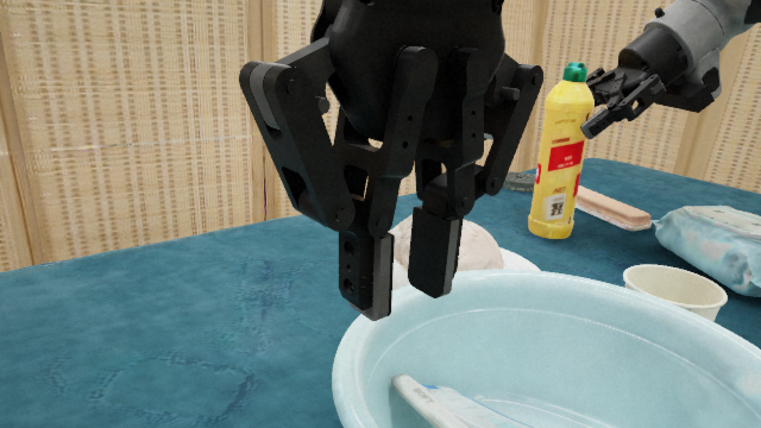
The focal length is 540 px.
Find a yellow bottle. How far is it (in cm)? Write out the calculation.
Position in the image: (548, 199)
Edges: (550, 238), (572, 82)
Size in pixels = √((572 - 550)² + (238 - 82)²) = 158 px
Physical size ≈ 21.1 cm
Depth = focal length × physical size / size in pixels = 540 × 21.1 / 158 = 72.1 cm
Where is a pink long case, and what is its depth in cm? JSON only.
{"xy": [592, 201], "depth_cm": 85.9}
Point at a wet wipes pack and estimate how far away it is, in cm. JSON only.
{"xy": [735, 257], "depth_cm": 60.0}
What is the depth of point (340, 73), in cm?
17.6
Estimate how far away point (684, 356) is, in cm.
35.8
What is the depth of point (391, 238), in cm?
20.6
